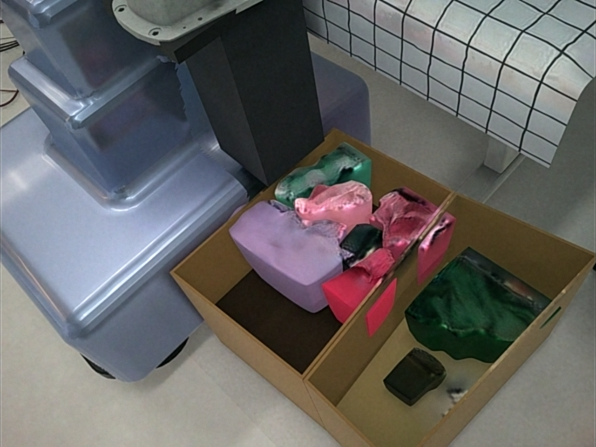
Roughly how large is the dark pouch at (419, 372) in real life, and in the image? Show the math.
True size ≈ 9.7 cm
Edge pixels: (396, 396), (435, 357)
Size in the image = sqrt((435 - 396)^2 + (396 - 357)^2) = 55 px
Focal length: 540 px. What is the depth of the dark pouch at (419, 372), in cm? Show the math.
Distance = focal length * true size / size in the image = 540 * 9.7 / 55 = 95.2 cm
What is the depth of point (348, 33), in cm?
77.6
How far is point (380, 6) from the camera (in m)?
0.690
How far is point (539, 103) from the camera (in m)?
0.601
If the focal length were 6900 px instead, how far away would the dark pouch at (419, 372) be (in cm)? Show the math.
Distance = focal length * true size / size in the image = 6900 * 9.7 / 55 = 1216.9 cm
